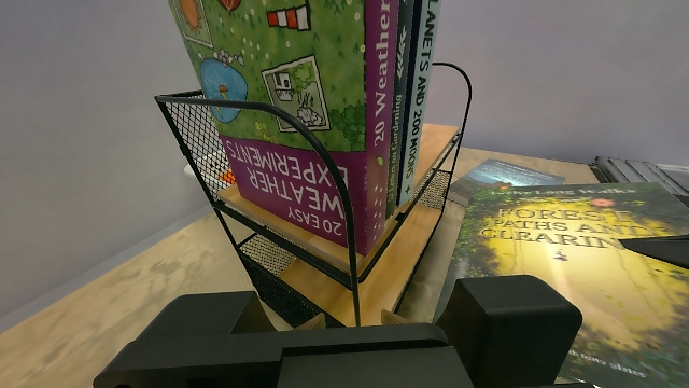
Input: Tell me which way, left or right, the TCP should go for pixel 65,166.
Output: left
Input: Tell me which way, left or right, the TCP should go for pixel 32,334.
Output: left
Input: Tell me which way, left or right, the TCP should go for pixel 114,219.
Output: left
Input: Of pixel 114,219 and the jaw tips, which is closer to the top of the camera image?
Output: pixel 114,219
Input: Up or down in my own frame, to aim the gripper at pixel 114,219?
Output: down
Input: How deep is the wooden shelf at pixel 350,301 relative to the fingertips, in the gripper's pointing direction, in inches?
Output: 3.5 inches
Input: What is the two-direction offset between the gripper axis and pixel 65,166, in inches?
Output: 15.3 inches left; 2.6 inches up
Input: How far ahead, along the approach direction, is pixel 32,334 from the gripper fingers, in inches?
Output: 3.4 inches
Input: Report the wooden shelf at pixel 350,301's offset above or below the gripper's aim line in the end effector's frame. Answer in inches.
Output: 3.2 inches down
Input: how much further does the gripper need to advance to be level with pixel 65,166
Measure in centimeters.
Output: 18.7 centimeters
